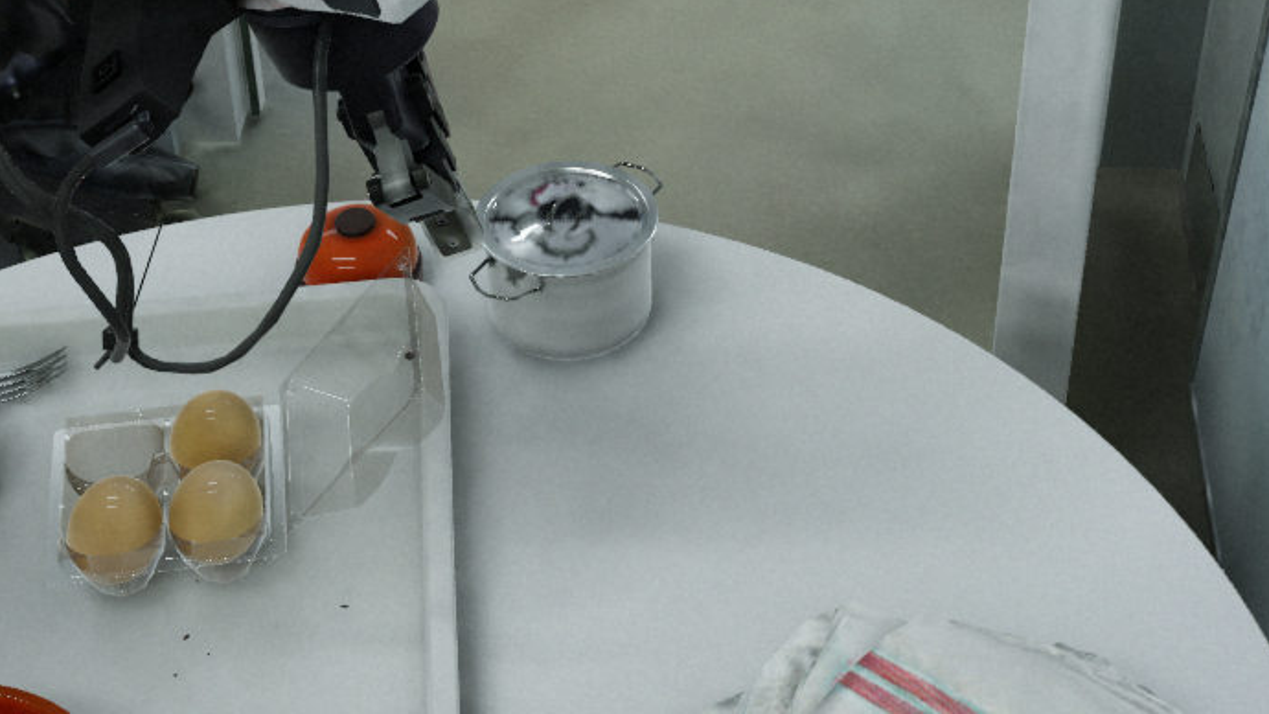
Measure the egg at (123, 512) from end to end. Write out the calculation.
Actual size ≈ 4.2 cm
Edges: (68, 522), (159, 506)
Apparent size = sqrt((159 - 68)^2 + (522 - 506)^2) = 92 px
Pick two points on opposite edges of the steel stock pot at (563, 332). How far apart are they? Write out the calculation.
Actual size ≈ 8.8 cm
Edges: (489, 307), (650, 298)
Apparent size = sqrt((650 - 489)^2 + (307 - 298)^2) = 161 px
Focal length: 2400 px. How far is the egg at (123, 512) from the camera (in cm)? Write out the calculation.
Depth = focal length * actual size / apparent size = 2400 * 4.2 / 92 = 109.6 cm
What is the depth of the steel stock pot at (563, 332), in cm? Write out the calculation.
Depth = focal length * actual size / apparent size = 2400 * 8.8 / 161 = 131.2 cm
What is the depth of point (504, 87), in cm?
269.2
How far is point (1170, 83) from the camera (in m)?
2.57
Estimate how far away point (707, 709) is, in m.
1.09
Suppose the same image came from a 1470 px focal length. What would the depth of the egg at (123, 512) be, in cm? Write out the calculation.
Depth = focal length * actual size / apparent size = 1470 * 4.2 / 92 = 67.1 cm
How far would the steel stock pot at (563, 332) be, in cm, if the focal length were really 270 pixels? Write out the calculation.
Depth = focal length * actual size / apparent size = 270 * 8.8 / 161 = 14.8 cm
